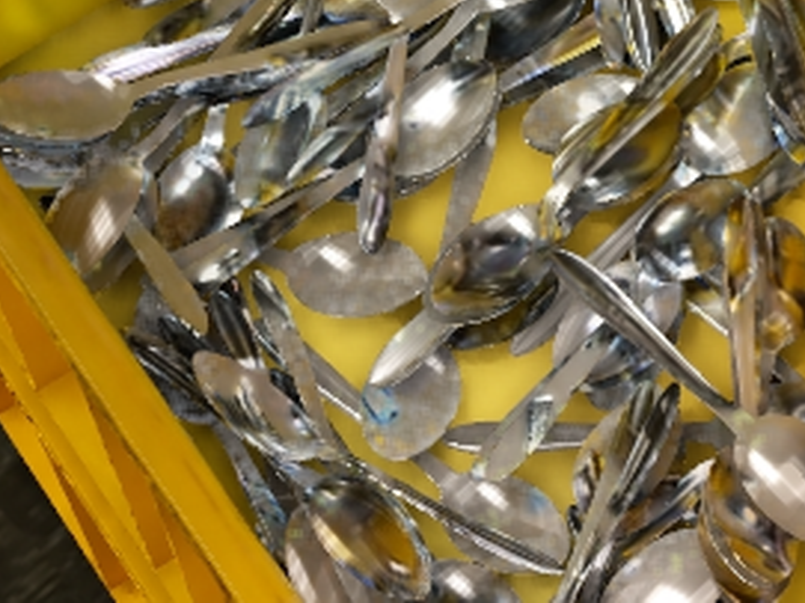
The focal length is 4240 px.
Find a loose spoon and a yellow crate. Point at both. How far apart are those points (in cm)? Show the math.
Loose spoon: pixel (372, 518), depth ≈ 172.3 cm
Yellow crate: pixel (99, 518), depth ≈ 176.2 cm
Difference across the image ≈ 11.6 cm
Depth difference = 176.2 − 172.3 = 3.9 cm
Total distance = √(difference across the image² + depth difference²) = √(11.6² + 3.9²) = 12.2 cm
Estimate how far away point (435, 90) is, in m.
1.832
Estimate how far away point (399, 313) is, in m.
1.804
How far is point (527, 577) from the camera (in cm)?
174.6
